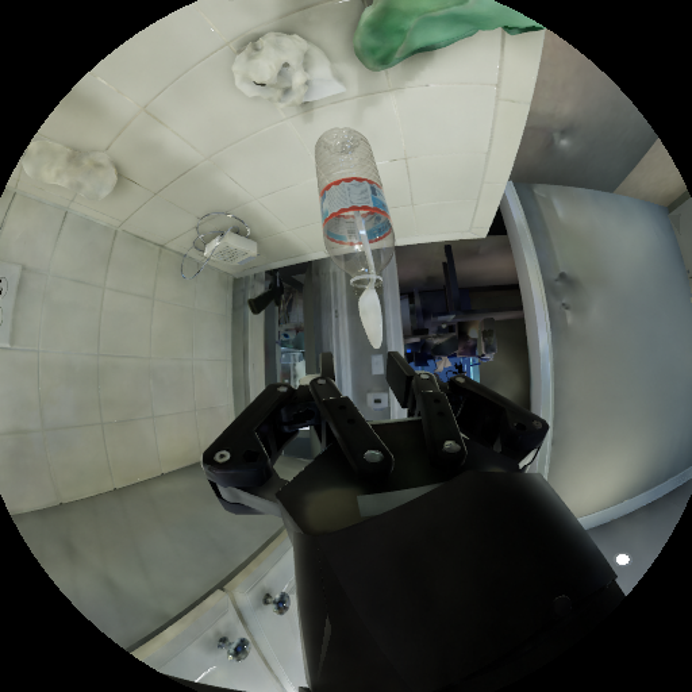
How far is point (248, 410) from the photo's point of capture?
9.6cm

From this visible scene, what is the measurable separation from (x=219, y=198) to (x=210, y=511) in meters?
0.45

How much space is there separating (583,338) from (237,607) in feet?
6.08

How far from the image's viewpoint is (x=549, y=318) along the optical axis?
3.928 feet

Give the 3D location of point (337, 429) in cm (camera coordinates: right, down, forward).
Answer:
(-0.3, 2.8, 8.3)

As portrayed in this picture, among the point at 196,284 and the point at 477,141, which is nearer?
the point at 477,141

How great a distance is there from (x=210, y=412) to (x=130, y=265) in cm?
35.6

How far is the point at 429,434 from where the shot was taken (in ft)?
0.27

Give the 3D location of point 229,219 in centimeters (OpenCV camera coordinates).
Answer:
(-19.7, -21.3, 37.0)

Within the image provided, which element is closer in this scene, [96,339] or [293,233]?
[96,339]

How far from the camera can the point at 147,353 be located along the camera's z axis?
14.85 inches

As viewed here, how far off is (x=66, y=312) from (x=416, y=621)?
1.566 feet

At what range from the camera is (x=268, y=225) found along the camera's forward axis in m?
0.41

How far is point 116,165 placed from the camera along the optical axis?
174 mm

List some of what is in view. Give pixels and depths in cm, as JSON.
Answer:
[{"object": "white charger", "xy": [238, 248], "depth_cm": 41.4}, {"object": "clear water bottle", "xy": [356, 248], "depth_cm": 19.0}, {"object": "white spoon", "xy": [376, 335], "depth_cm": 20.1}, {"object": "white crumpled paper", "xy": [316, 73], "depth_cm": 13.4}]

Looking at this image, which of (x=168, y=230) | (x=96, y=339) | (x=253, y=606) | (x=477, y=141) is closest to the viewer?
(x=253, y=606)

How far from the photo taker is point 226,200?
1.044 feet

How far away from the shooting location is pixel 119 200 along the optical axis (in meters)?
0.24
